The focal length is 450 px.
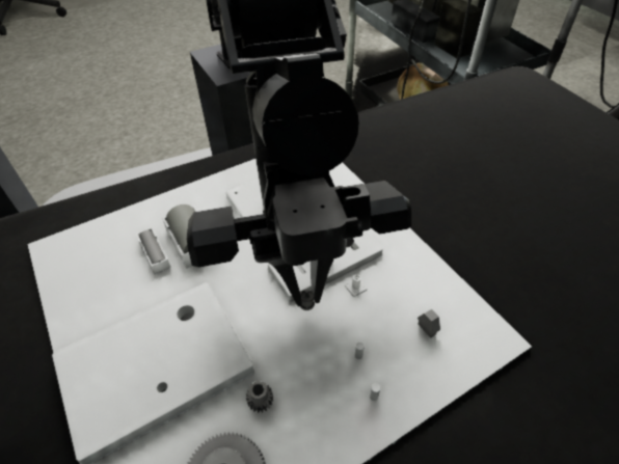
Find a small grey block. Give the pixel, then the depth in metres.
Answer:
(427, 319), 0.415 metres

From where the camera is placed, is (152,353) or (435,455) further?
(152,353)

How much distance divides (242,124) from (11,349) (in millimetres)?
527

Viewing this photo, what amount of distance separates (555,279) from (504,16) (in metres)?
1.279

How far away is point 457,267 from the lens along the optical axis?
1.610 ft

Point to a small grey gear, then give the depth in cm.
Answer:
(257, 404), 37.7 cm

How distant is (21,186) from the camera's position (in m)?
0.815

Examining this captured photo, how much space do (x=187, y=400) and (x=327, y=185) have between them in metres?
0.213

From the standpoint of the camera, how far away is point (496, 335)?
42.8 centimetres

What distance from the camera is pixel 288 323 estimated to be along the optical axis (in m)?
0.440

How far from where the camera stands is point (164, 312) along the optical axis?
433 millimetres

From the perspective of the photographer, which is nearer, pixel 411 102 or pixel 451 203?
pixel 451 203

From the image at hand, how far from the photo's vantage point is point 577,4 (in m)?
1.297

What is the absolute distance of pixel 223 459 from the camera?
1.115 ft

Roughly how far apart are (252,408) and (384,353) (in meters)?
0.128

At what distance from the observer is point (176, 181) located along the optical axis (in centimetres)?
59.0

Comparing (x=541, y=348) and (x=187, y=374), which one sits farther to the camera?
(x=541, y=348)

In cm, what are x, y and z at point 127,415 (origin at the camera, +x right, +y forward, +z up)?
(-14.9, 36.9, -15.0)

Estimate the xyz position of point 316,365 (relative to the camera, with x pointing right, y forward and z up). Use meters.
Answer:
(0.006, 0.410, -0.121)
